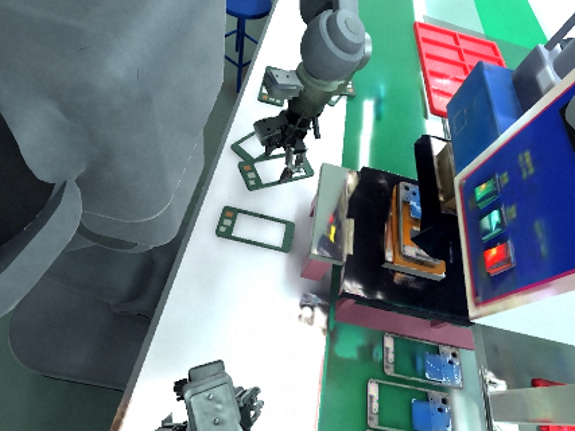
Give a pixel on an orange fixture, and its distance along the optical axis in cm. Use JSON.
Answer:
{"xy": [426, 270], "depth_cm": 57.2}

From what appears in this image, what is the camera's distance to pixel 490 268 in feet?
0.959

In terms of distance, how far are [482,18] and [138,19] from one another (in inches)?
72.64

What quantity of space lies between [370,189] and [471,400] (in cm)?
45.1

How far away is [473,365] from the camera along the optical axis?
0.656m

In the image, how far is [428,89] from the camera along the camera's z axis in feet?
3.644

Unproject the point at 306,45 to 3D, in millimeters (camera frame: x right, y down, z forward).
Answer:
(28, -250, 477)

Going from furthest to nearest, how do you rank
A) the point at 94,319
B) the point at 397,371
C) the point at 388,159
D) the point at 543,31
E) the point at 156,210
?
the point at 543,31
the point at 94,319
the point at 388,159
the point at 397,371
the point at 156,210

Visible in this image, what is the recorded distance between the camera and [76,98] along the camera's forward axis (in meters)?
0.224

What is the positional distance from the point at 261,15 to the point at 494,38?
1142 millimetres

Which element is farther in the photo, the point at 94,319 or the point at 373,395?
the point at 94,319

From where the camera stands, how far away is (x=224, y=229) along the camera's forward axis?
69.4 cm

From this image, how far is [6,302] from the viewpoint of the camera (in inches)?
8.27

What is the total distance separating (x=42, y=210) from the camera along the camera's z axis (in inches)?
8.89

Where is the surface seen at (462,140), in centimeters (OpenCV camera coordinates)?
(21.9, -9.4, 40.5)

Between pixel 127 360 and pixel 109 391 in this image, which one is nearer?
pixel 127 360

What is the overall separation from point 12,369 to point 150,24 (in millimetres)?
1368

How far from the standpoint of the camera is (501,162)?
0.321 metres
